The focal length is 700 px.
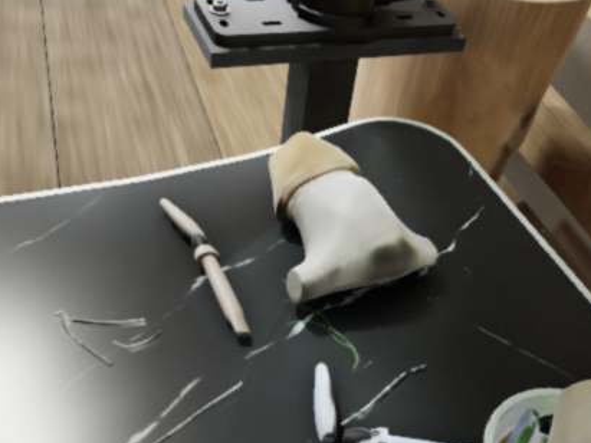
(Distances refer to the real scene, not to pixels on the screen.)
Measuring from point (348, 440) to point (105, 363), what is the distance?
10.6cm

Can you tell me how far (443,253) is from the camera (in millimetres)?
376

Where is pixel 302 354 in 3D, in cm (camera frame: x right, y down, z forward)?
(0.3, 5.9, 31.6)

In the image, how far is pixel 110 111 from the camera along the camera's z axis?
1045mm

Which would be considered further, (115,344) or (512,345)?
(512,345)

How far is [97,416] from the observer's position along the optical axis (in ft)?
0.931

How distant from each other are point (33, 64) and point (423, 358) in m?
0.968

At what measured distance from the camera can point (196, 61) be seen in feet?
3.880

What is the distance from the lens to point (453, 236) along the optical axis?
0.388m

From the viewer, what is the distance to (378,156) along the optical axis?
439 millimetres

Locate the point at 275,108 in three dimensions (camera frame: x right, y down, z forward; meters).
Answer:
(-0.030, -0.175, 1.101)

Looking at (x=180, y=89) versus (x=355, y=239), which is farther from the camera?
(x=180, y=89)

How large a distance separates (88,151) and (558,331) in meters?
0.761

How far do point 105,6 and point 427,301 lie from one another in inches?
43.61

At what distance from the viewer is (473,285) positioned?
1.181 ft

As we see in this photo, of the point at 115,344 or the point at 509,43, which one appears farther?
the point at 509,43

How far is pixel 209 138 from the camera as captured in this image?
1.021 m
